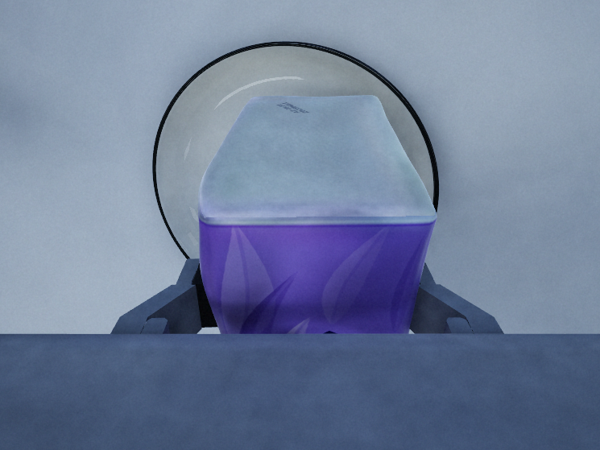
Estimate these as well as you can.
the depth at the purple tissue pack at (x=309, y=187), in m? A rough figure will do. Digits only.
0.11

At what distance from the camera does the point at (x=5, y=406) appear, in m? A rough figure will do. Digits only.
0.08

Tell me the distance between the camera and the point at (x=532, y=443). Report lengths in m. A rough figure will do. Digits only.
0.08

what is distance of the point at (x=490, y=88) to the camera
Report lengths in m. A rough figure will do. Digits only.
0.25

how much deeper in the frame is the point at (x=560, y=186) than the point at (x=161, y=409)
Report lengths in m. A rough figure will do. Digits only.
0.18

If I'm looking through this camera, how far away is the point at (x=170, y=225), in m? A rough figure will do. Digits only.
0.29

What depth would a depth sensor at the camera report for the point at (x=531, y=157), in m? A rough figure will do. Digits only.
0.26

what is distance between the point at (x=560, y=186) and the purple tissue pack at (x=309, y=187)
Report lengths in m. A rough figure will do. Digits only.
0.22

